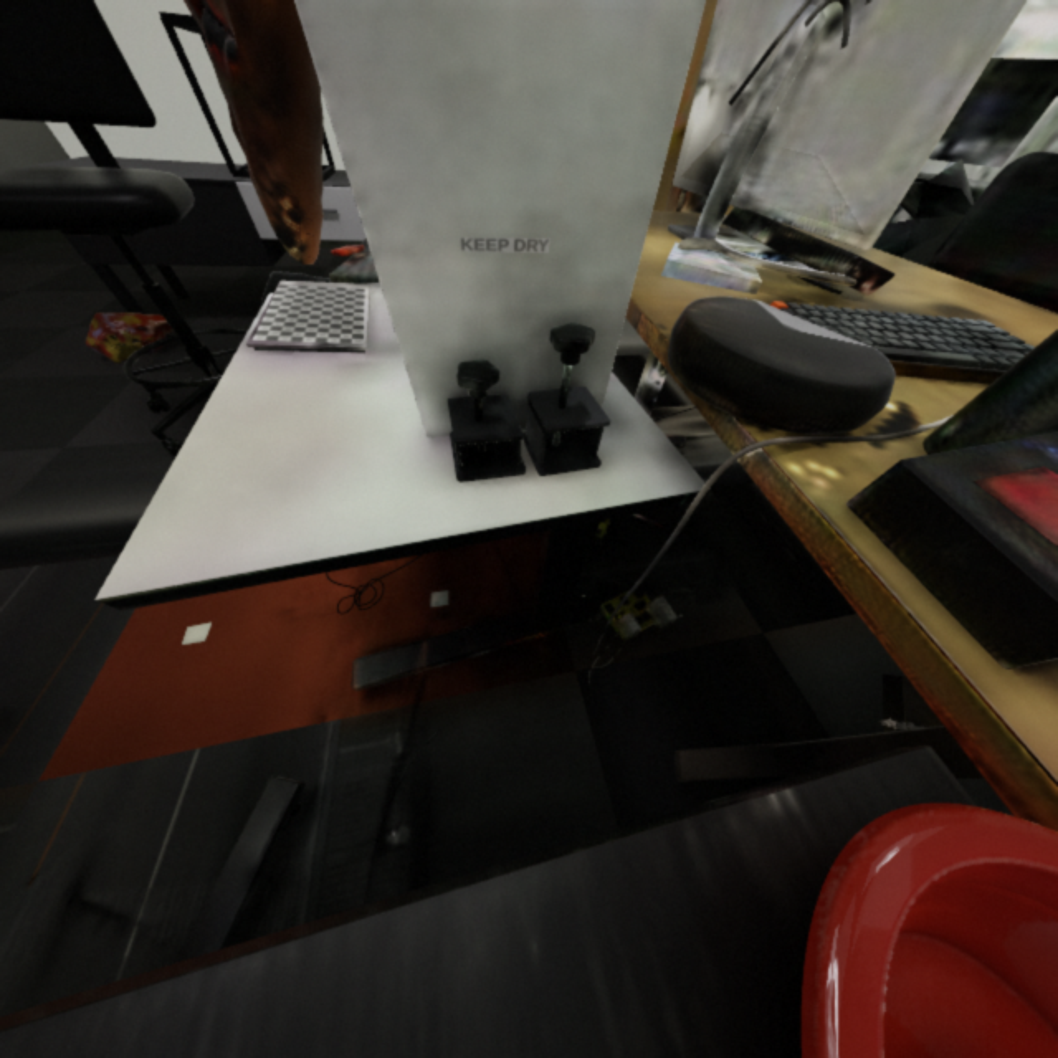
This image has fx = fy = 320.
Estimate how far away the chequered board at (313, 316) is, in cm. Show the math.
True span ≈ 20.4 cm
Edges: (261, 314), (368, 319)
Apparent span = √((368 − 261)² + (319 − 314)²) = 107 px
Distance = focal length × true span / apparent span = 320 × 20.4 / 107 = 61.0 cm
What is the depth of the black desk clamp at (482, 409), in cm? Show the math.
True span ≈ 13.1 cm
Edges: (477, 360), (491, 479)
Apparent span = √((491 − 477)² + (479 − 360)²) = 120 px
Distance = focal length × true span / apparent span = 320 × 13.1 / 120 = 34.9 cm
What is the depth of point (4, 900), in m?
0.580
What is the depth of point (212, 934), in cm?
50.3
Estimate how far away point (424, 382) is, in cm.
38.4
